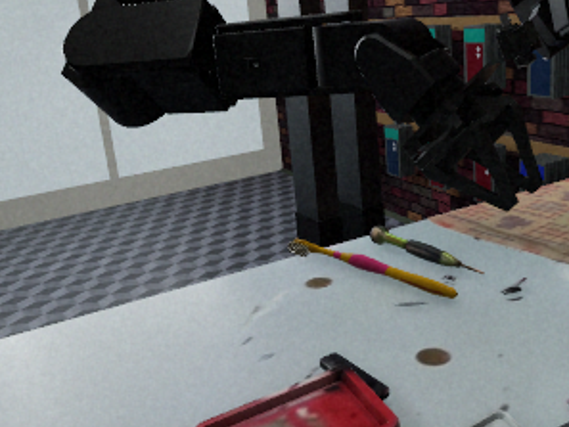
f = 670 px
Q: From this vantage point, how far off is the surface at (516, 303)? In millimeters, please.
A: 508 mm
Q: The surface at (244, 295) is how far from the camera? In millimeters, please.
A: 574 mm
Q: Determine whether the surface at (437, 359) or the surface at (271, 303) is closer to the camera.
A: The surface at (437, 359)
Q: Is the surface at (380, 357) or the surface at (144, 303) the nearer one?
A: The surface at (380, 357)
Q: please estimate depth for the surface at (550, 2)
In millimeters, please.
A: 1069 mm
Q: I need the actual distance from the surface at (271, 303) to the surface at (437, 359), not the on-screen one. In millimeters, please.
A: 158 mm
